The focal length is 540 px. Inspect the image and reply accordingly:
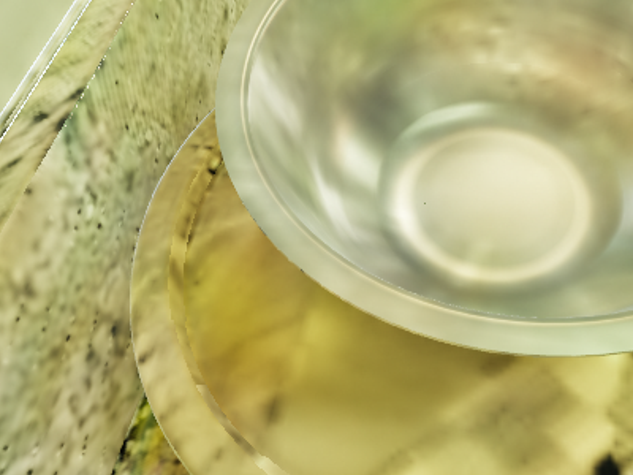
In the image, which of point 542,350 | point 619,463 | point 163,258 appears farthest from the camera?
point 163,258

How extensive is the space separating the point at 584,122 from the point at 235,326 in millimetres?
126

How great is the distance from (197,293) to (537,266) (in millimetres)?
101

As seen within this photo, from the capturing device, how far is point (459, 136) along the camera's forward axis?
0.179 meters

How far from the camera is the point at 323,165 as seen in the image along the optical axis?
15.9cm

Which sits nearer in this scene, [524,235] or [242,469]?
[242,469]

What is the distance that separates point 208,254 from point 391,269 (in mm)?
61

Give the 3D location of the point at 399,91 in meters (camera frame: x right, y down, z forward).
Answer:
(0.028, -0.048, 0.178)

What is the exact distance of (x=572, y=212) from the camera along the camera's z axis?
157 mm

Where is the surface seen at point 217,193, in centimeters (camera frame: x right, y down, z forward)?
(-3.3, -1.4, 18.7)

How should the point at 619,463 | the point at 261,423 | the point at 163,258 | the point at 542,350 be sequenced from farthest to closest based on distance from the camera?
the point at 163,258, the point at 261,423, the point at 619,463, the point at 542,350

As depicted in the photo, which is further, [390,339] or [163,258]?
[163,258]

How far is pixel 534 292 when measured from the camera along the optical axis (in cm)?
14.5

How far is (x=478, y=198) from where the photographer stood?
6.51 inches

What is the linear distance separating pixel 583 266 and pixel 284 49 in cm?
10.1

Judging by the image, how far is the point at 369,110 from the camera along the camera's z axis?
0.175m

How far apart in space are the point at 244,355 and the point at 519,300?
0.258 ft

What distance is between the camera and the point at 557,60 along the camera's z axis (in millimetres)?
170

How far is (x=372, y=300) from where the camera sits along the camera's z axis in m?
0.096

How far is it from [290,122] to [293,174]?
0.017 metres

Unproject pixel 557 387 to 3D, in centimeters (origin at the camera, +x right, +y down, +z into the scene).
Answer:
(6.3, 3.9, 13.4)

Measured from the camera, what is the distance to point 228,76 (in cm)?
13.1
